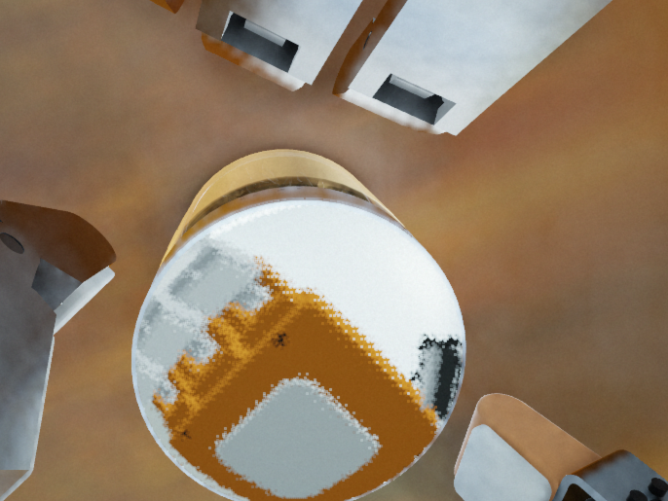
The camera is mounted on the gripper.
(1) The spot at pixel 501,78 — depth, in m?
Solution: 0.148 meters.
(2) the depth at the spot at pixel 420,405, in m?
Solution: 0.164 meters.
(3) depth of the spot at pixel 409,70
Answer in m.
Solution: 0.154 meters.
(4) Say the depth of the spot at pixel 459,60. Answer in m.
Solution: 0.146 meters.
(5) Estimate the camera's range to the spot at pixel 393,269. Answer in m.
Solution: 0.154 meters.
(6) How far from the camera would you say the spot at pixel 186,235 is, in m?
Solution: 0.162 meters.
